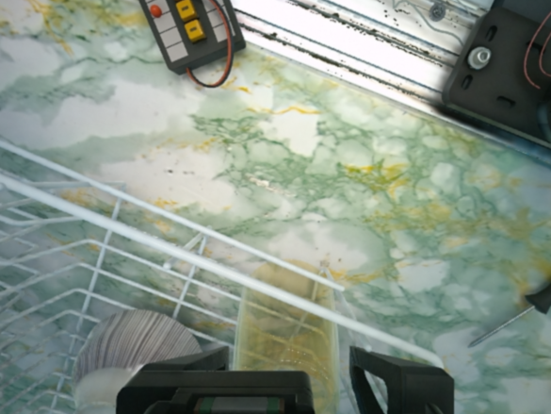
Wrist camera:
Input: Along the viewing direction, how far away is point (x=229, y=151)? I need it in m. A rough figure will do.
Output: The camera is 0.23 metres from point (x=229, y=151).
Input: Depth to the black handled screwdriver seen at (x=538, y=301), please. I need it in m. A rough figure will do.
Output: Maybe 0.24 metres.
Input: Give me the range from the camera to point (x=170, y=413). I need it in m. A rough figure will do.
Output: Point (x=170, y=413) sits about 0.09 metres away.
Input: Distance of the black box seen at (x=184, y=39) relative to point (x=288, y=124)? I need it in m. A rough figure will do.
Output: That's roughly 0.10 metres.
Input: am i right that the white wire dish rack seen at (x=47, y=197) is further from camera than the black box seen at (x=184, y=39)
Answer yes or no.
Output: No.
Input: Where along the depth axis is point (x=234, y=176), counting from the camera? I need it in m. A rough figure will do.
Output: I'd estimate 0.24 metres.
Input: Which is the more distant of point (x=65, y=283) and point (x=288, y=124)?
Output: Point (x=65, y=283).
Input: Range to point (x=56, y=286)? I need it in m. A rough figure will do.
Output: About 0.27 metres.
